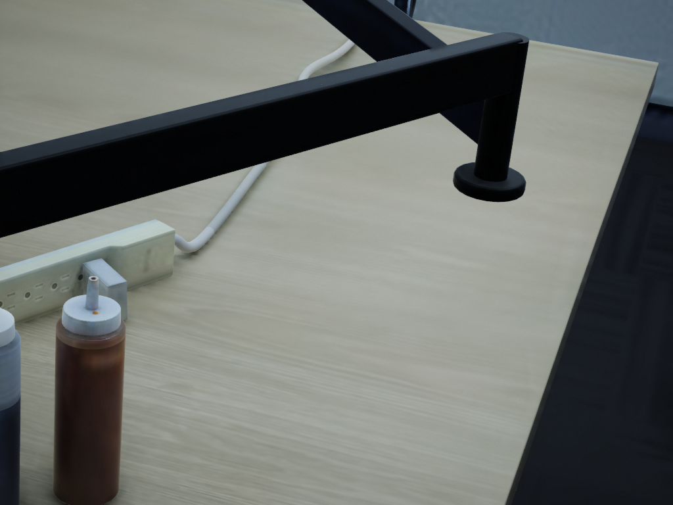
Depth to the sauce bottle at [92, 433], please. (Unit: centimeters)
107 centimetres

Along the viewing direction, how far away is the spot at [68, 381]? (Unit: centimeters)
105 centimetres

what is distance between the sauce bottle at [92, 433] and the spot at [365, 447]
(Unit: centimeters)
24 centimetres

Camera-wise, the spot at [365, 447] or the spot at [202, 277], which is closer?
the spot at [365, 447]

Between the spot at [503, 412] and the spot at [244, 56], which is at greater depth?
the spot at [244, 56]

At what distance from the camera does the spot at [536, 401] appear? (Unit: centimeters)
129 centimetres

